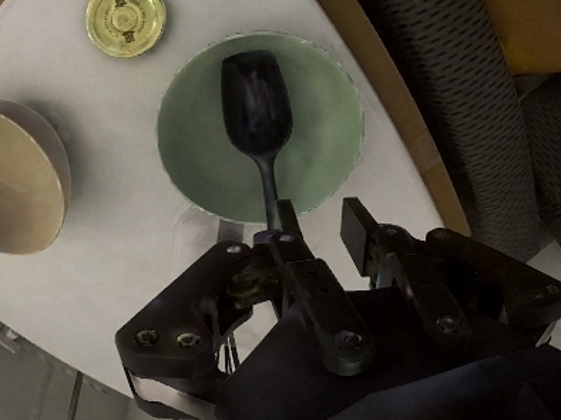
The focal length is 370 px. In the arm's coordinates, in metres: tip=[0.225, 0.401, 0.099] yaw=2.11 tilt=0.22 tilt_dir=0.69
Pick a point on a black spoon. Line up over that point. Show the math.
Black spoon: at (265, 127)
Spot straight below the gripper: (278, 113)
Gap right in the image: about -0.010 m
Gap up in the image: about -0.011 m
Image right, in the arm's axes = (cos(yaw), sin(yaw)) = (cos(2.11), sin(2.11)) = (-0.513, 0.858)
Image up, in the arm's axes = (-sin(yaw), cos(yaw)) = (-0.858, -0.513)
Move = gap right * image right + gap up * image up = -0.010 * (-0.513, 0.858) + (-0.011) * (-0.858, -0.513) = (0.015, -0.003) m
Target = tip + move = (0.225, 0.401) + (0.015, -0.003) = (0.240, 0.398) m
Length of the move = sqrt(0.015^2 + (-0.003)^2) = 0.015 m
Lined up already (within 0.02 m)? 0.015 < 0.02, so yes
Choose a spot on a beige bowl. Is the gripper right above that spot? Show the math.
Beige bowl: at (12, 181)
Spot straight below the gripper: (278, 113)
Gap right in the image: about -0.269 m
Gap up in the image: about -0.060 m
Image right, in the arm's axes = (cos(yaw), sin(yaw)) = (cos(2.11), sin(2.11)) = (-0.513, 0.858)
Image up, in the arm's axes = (-sin(yaw), cos(yaw)) = (-0.858, -0.513)
Move = gap right * image right + gap up * image up = -0.269 * (-0.513, 0.858) + (-0.060) * (-0.858, -0.513) = (0.189, -0.200) m
Target = tip + move = (0.225, 0.401) + (0.189, -0.200) = (0.414, 0.201) m
Length of the move = sqrt(0.189^2 + (-0.200)^2) = 0.275 m
Lined up (within 0.02 m)? 0.275 >= 0.02, so no
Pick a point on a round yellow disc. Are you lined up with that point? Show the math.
Round yellow disc: at (128, 23)
Spot straight below the gripper: (278, 113)
Gap right in the image: about -0.115 m
Gap up in the image: about 0.077 m
Image right, in the arm's axes = (cos(yaw), sin(yaw)) = (cos(2.11), sin(2.11)) = (-0.513, 0.858)
Image up, in the arm's axes = (-sin(yaw), cos(yaw)) = (-0.858, -0.513)
Move = gap right * image right + gap up * image up = -0.115 * (-0.513, 0.858) + 0.077 * (-0.858, -0.513) = (-0.007, -0.138) m
Target = tip + move = (0.225, 0.401) + (-0.007, -0.138) = (0.218, 0.263) m
Length of the move = sqrt((-0.007)^2 + (-0.138)^2) = 0.138 m
Lined up (within 0.02 m)? 0.138 >= 0.02, so no
